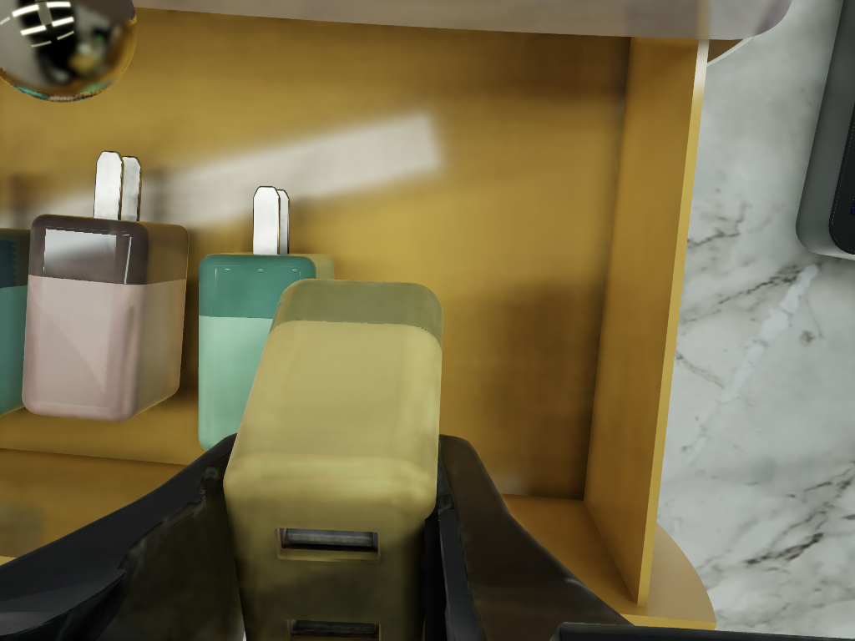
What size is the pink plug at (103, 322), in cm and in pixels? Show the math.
Actual size: about 6.3 cm
Edges: (97, 420), (115, 151)
Size in the image = sqrt((115 - 97)^2 + (420 - 151)^2) = 270 px
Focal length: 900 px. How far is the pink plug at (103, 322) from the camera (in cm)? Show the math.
Depth = focal length * actual size / size in the image = 900 * 6.3 / 270 = 21.0 cm
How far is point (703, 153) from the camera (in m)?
0.329
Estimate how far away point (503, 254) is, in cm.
23.8
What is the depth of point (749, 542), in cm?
34.1
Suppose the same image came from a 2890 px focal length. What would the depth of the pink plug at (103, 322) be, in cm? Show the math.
Depth = focal length * actual size / size in the image = 2890 * 6.3 / 270 = 67.4 cm
